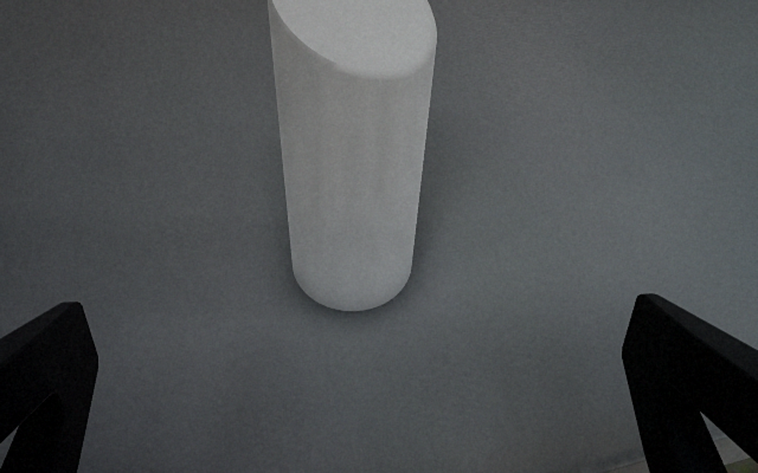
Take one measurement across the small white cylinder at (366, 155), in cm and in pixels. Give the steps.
Physical span ~ 3.2 cm
Edge pixels: (281, 155), (423, 155)
Span in the image = 423 - 281 = 142 px
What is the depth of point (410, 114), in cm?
14.6
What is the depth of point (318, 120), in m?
0.142
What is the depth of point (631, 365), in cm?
11.7
